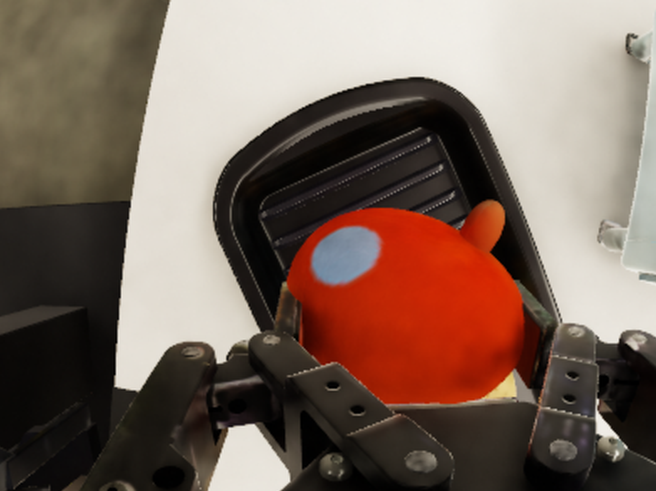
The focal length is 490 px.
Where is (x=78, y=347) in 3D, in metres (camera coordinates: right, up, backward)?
(-0.486, -0.196, -0.863)

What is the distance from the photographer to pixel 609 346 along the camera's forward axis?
0.122 metres

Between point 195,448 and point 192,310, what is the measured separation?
192 mm

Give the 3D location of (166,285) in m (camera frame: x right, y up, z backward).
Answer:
(-0.095, -0.023, -0.281)

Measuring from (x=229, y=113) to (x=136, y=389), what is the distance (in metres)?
0.178

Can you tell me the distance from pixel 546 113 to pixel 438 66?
0.073 m

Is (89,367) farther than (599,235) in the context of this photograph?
Yes

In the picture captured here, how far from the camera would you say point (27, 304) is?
0.914 m

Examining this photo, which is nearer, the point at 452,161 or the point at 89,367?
the point at 452,161

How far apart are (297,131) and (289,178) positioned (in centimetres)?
3.1

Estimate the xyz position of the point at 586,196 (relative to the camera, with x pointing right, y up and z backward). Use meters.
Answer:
(0.161, 0.031, -0.279)

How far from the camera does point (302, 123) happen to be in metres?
0.250

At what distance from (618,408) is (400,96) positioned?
186 millimetres

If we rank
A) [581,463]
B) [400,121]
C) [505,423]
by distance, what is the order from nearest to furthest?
[581,463] → [505,423] → [400,121]

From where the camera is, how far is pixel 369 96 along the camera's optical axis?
0.250 m

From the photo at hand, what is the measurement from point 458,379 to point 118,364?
0.749ft

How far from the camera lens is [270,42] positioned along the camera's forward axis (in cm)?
27.7

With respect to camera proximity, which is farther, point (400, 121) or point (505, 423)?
point (400, 121)

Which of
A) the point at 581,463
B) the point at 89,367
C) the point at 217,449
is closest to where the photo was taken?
the point at 581,463

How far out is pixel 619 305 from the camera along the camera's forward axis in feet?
0.923

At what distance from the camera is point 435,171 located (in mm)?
274

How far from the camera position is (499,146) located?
0.914ft

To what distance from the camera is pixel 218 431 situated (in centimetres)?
11.7
